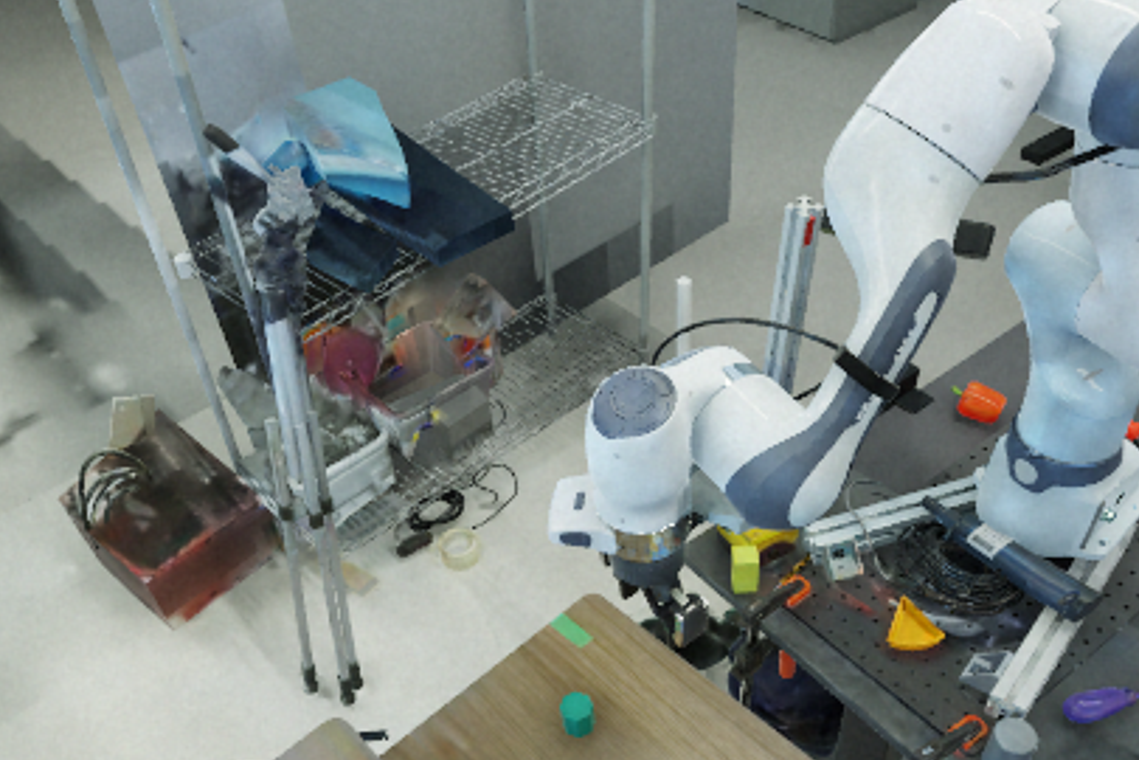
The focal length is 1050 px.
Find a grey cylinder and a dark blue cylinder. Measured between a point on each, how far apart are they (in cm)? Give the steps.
Grey cylinder: pixel (1011, 758), depth ≈ 111.0 cm
Dark blue cylinder: pixel (1075, 606), depth ≈ 119.0 cm
Offset in the image plane ≈ 18.9 cm
Depth offset = 119.0 − 111.0 = 8.0 cm
Distance = √(offset in the image plane² + depth offset²) = √(18.9² + 8.0²) = 20.5 cm
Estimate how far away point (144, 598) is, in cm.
233.5
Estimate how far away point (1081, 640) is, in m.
1.240
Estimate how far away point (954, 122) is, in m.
0.761
